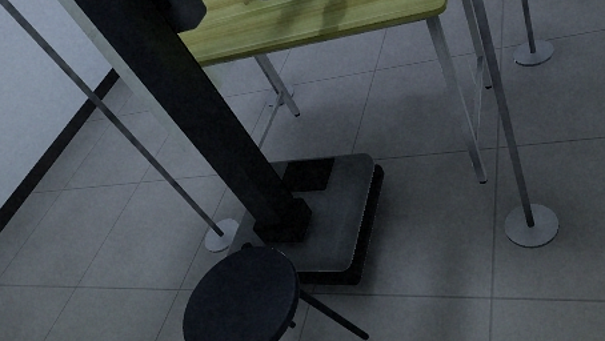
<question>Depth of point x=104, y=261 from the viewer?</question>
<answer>2.40 metres</answer>
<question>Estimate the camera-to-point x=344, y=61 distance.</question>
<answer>2.65 metres</answer>
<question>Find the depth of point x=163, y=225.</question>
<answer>2.39 metres</answer>
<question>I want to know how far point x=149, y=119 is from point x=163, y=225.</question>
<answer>0.99 metres</answer>
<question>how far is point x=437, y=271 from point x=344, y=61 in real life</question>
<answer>1.38 metres</answer>
